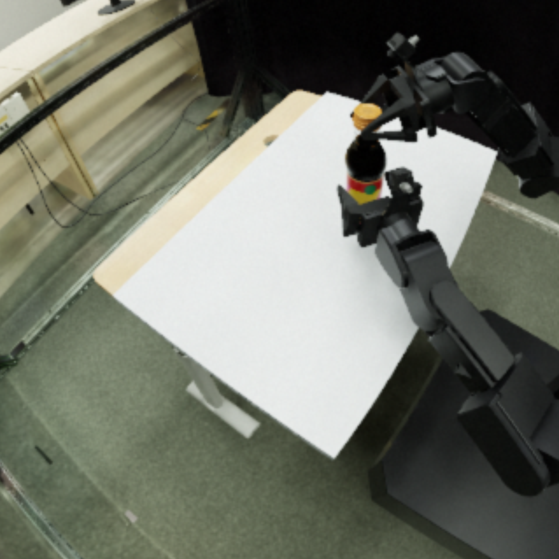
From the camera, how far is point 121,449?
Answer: approx. 3.9 feet
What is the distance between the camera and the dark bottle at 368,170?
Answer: approx. 1.9 feet
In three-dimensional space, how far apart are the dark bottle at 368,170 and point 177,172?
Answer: approx. 5.0 feet
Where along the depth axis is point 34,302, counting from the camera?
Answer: approx. 5.0 feet
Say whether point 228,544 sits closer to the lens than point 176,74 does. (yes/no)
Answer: yes
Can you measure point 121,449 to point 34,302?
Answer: approx. 2.6 feet
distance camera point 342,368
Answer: approx. 2.1 feet
